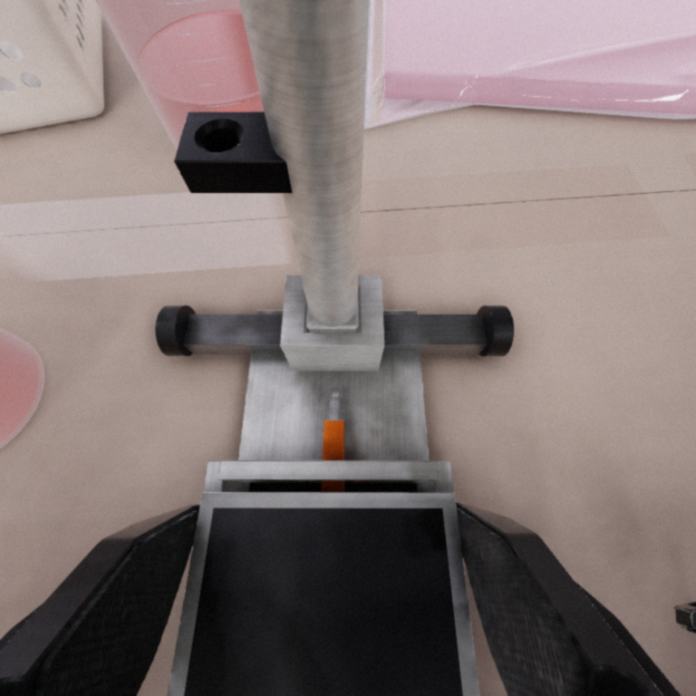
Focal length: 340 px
Input: Given 100mm, is the surface at column 538, row 488 nearer the camera than that?
Output: No
Input: Given 60mm, is the long lever at column 335, row 448 nearer the camera than that?
Output: No
Input: Given 130mm, is the pillar at column 325, row 135 nearer the camera than that?
Output: Yes
Input: Given 100mm, is the surface at column 556, row 131 nearer the camera than that?
Output: No
Input: Given 100mm, is the surface at column 653, row 267 nearer the camera than that?
Output: No
Input: Given 60mm, is the surface at column 227, row 130 nearer the camera than that?
Output: No
Input: Camera-to-surface at column 691, row 594 range? Measure in mm. Digits only.
Output: 131
Input: Is the surface at column 662, row 642 less than 80mm out from the lens?
Output: No
